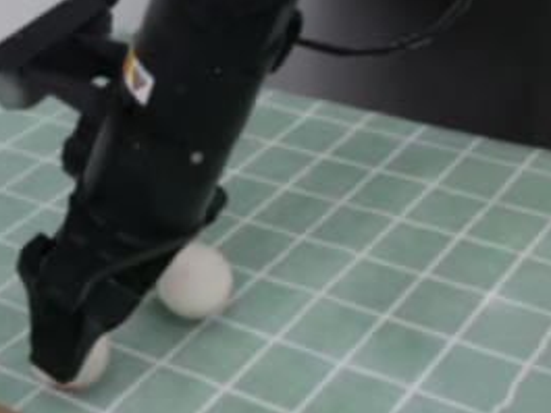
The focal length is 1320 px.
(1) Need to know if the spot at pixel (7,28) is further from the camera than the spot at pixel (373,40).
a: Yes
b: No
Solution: b
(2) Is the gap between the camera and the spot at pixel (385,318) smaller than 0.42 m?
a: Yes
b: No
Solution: b
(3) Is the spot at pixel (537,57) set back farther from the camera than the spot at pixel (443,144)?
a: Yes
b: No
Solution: a
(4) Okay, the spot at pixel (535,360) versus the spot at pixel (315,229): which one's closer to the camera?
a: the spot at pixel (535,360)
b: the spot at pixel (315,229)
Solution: a
